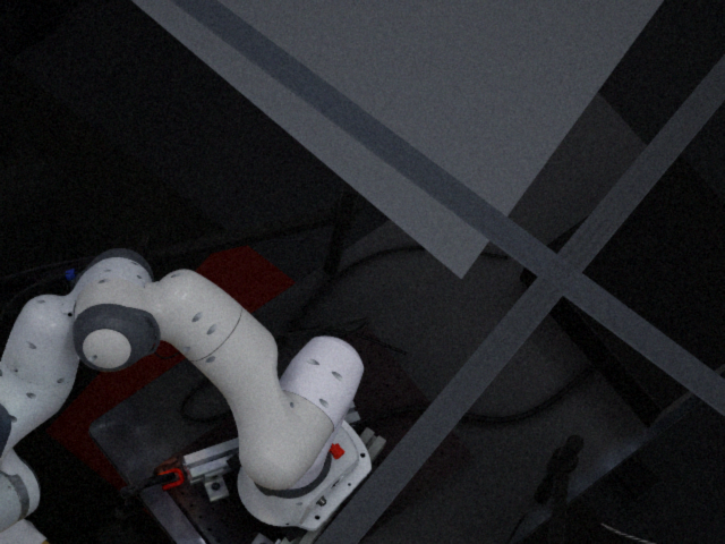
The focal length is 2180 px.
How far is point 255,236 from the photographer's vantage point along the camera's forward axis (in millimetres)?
3549

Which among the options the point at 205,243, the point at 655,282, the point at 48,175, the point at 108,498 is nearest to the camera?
the point at 205,243

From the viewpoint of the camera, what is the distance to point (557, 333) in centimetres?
380.8

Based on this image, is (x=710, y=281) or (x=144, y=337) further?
(x=710, y=281)

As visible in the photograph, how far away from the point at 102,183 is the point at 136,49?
34.5 cm

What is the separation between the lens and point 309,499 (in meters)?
3.46

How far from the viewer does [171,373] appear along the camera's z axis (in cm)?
368.1

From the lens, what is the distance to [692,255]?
12.479 feet

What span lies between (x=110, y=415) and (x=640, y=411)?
0.90 m

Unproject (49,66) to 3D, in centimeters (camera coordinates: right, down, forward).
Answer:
(-69.7, -45.8, 485.4)

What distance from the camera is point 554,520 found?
3.47 m

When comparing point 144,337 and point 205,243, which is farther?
point 205,243

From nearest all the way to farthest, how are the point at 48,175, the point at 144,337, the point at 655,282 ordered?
1. the point at 144,337
2. the point at 655,282
3. the point at 48,175

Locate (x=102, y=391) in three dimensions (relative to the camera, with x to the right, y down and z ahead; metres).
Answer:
(-0.543, 0.249, 4.550)

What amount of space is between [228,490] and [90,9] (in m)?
1.69

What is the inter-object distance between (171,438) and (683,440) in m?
1.44

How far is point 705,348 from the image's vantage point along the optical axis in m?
3.73

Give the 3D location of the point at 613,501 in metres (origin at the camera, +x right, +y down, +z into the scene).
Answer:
(0.528, 0.483, 4.587)

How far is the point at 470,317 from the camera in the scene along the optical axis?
12.460 feet

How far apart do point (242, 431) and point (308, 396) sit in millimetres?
110

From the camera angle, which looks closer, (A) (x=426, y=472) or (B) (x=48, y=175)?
(A) (x=426, y=472)

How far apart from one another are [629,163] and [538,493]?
67.8 centimetres

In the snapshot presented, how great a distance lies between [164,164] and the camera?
15.706 ft
